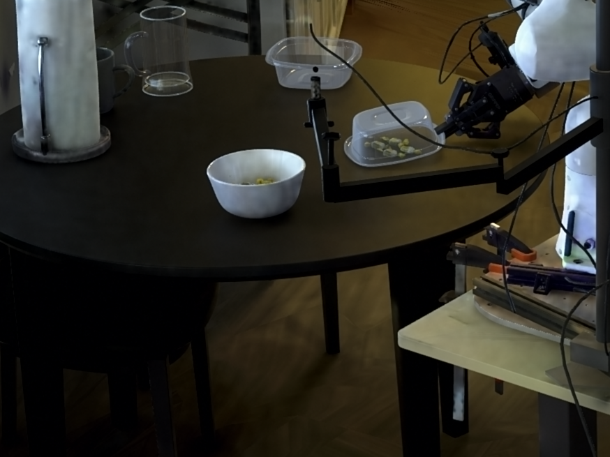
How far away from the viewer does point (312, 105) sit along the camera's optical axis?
9.877ft

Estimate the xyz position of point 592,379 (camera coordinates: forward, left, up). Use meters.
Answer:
(3.196, -0.401, -0.210)

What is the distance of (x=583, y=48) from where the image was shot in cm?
332.7

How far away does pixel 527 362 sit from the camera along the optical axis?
327.1cm

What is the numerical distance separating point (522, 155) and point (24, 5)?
904 mm

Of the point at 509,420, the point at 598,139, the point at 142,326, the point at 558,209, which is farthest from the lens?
the point at 558,209

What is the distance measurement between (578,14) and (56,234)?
37.62 inches

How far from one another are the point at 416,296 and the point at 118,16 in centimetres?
158.8

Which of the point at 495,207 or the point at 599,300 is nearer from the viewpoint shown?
the point at 599,300

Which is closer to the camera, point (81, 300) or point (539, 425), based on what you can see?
point (539, 425)

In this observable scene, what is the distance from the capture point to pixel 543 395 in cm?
363.2

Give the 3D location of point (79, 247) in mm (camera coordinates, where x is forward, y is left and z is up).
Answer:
(3692, 363, -30)

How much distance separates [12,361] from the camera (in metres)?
4.577

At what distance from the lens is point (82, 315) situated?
13.542 ft

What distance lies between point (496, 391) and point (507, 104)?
54.3 cm

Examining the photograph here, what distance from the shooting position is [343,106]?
4269mm

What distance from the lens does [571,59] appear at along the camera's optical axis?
3.331m

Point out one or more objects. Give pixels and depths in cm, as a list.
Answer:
- clear glass mug (172, 69): 434.4 cm
- bowl (230, 170): 383.3 cm
- paper towel holder (47, 153): 404.6 cm
